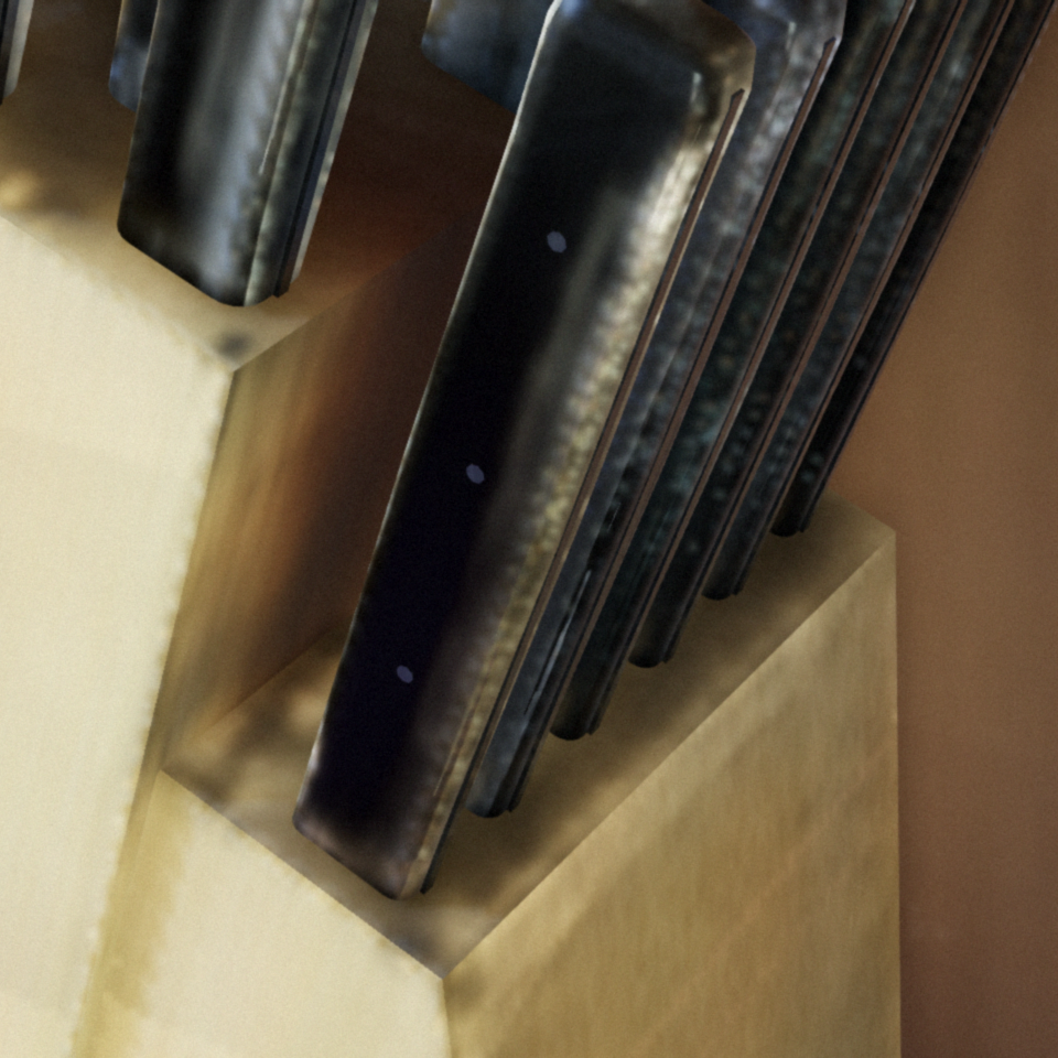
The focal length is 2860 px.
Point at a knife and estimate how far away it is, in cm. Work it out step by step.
Pixel: (223, 231)
Edge pixels: (137, 105), (332, 161)
Size in the image = sqrt((332 - 137)^2 + (161 - 105)^2) = 203 px
True size ≈ 1.8 cm
Depth = focal length * true size / size in the image = 2860 * 1.8 / 203 = 25.4 cm
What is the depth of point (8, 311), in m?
0.28
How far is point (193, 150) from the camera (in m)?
0.26
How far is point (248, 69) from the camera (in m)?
0.25
